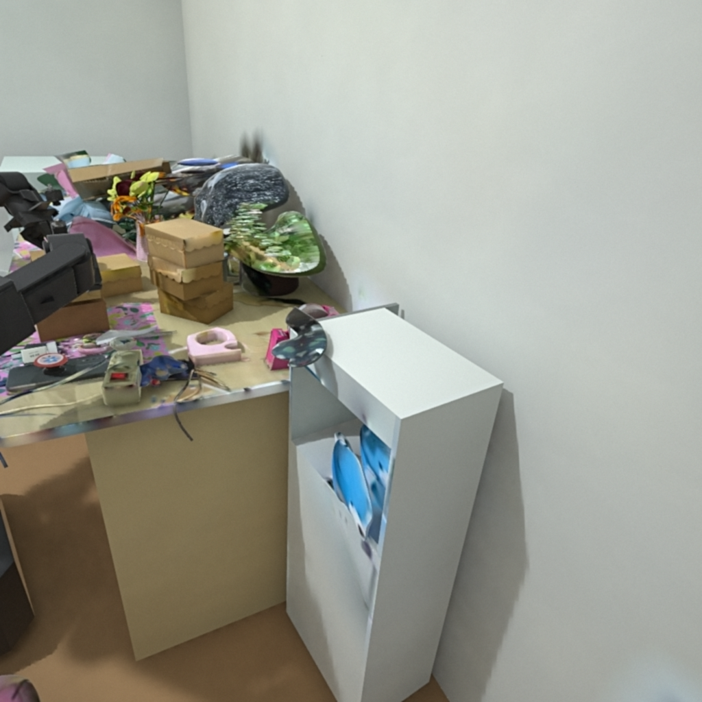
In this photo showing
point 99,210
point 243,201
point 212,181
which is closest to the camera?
point 243,201

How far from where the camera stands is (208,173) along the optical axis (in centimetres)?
170.7

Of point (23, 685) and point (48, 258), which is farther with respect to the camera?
point (23, 685)

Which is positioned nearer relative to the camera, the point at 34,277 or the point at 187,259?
the point at 34,277

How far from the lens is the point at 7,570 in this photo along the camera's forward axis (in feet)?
3.821

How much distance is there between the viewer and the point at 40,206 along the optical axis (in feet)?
3.654

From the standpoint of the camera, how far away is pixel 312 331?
911mm

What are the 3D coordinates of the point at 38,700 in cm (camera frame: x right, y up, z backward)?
(-63.6, -71.0, -103.2)

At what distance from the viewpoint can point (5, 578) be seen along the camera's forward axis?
1161mm

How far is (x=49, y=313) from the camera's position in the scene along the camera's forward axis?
825mm

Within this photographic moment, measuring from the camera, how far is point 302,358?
838 millimetres

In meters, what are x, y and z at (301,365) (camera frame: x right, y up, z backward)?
(-0.080, -0.023, -0.827)

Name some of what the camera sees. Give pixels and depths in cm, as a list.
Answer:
- beige power strip (116, 391): 89.4 cm
- brown box (211, 275): 118.6 cm
- green leafy plant (297, 244): 127.3 cm
- dark curved scrap (312, 351): 84.9 cm

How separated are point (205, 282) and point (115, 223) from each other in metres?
0.604

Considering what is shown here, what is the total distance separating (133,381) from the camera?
2.985ft

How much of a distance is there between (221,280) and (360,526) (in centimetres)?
67.5

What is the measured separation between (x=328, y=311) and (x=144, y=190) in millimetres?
721

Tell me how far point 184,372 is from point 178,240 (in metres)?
0.304
